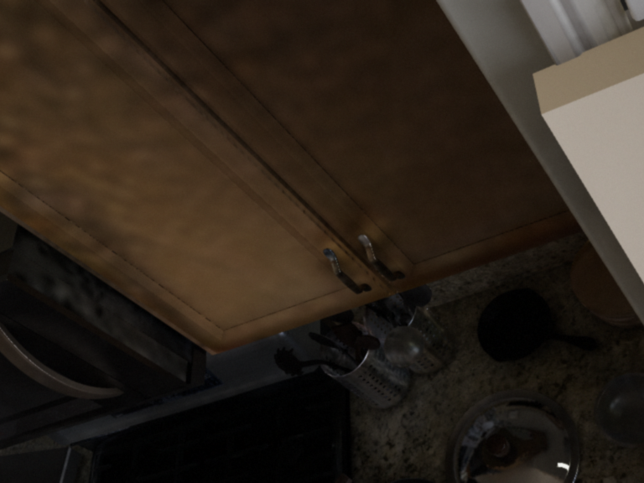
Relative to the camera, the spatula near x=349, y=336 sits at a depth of 1.77 m.
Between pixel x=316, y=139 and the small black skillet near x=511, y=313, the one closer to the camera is pixel x=316, y=139.
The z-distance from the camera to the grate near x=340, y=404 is 1.92 m.
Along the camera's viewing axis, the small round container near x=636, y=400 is 1.60 m out.
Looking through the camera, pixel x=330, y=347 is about 1.86 m away.
